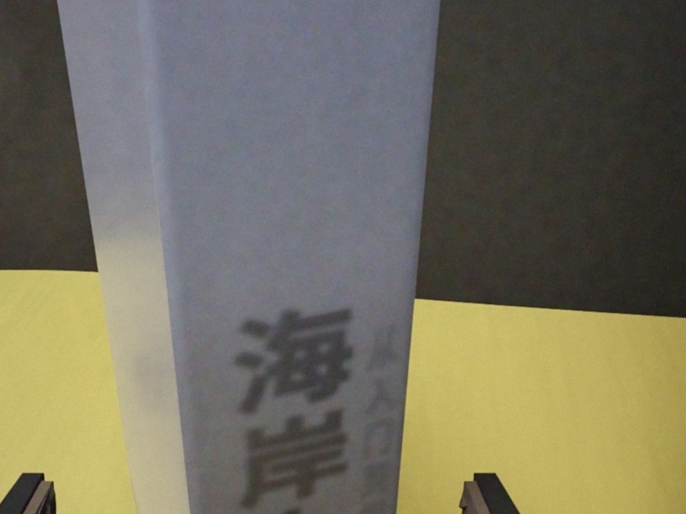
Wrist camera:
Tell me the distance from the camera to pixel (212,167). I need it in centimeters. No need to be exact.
9cm

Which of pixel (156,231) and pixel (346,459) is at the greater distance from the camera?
pixel (346,459)

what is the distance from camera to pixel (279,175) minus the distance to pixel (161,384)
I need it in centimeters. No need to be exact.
-3cm

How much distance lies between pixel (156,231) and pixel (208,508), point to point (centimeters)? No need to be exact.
4cm

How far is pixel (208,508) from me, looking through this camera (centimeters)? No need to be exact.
12cm

